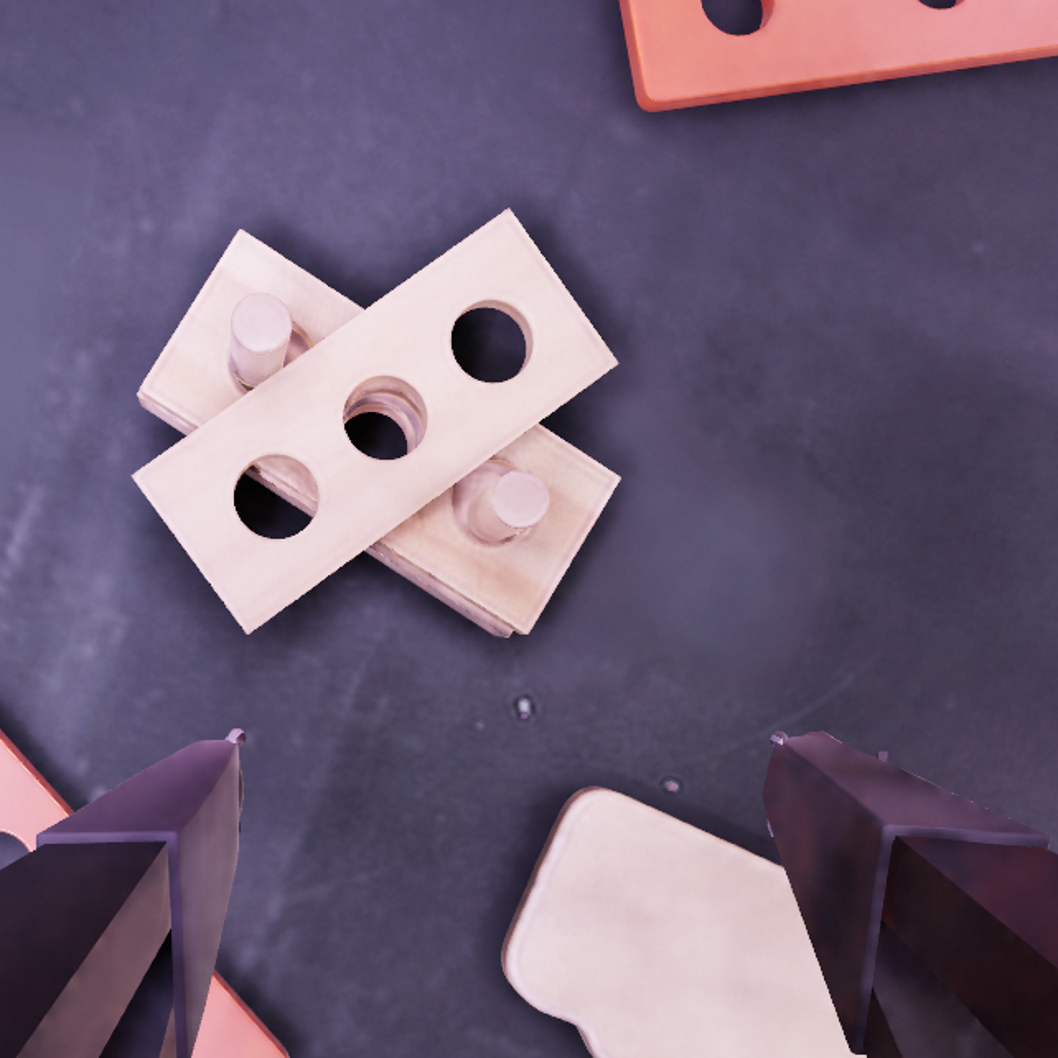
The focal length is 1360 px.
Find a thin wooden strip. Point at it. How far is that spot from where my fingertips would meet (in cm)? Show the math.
Where the fingertips would meet: at (505, 751), depth ≈ 15.2 cm
Thin wooden strip: at (401, 346), depth ≈ 20.1 cm
Forward = object depth - fingertip depth = 20.1 - 15.2 = 4.9 cm
Right of the fingertips ≈ -1.2 cm
Down from the fingertips ≈ -5.5 cm
Distance = sqrt(forward^2 + right^2 + down^2) = sqrt(4.9^2 + (-1.2)^2 + (-5.5)^2) = 7.5 cm
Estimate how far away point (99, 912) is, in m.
0.107
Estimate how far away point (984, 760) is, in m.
0.235
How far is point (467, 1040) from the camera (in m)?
0.223
